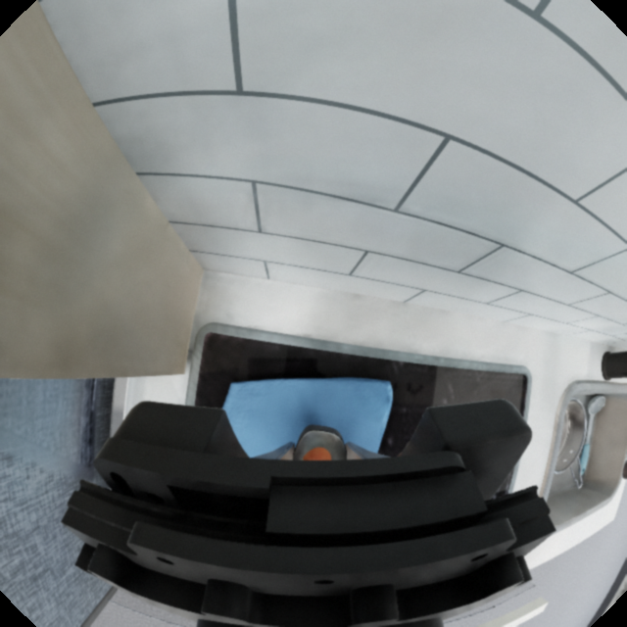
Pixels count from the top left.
Input: Could you estimate how far the spot at <563, 398> is from the camera in centimetres? No need to be exact. Say it as you would aloud.
Output: twenty centimetres
Input: Along the viewing direction, how far away is the spot at <103, 420> in centimetres? No need to be exact. Say it as you would aloud.
Output: twenty-four centimetres
Input: Quick check: how far is the spot at <103, 420> from the spot at <522, 331> in centimetres? No need to be exact. Say it as you would aloud.
Output: forty-three centimetres
Input: distance from the spot at <531, 373> to the spot at <452, 225> in centimetres? No need to be exact. Say it as you would aloud.
Output: twenty-one centimetres
Input: I want to know how far the spot at <611, 236> is from the camera. (Unit: centimetres) No need to be exact. Say it as you would aloud.
Output: six centimetres
Input: What's the camera's distance to the spot at <452, 225> in centimetres? No need to be exact. Say it as you would aloud.
Output: nine centimetres
Input: Along the viewing direction, how far away is the spot at <245, 272> in centimetres? No need to be exact. Say it as you would aloud.
Output: nineteen centimetres
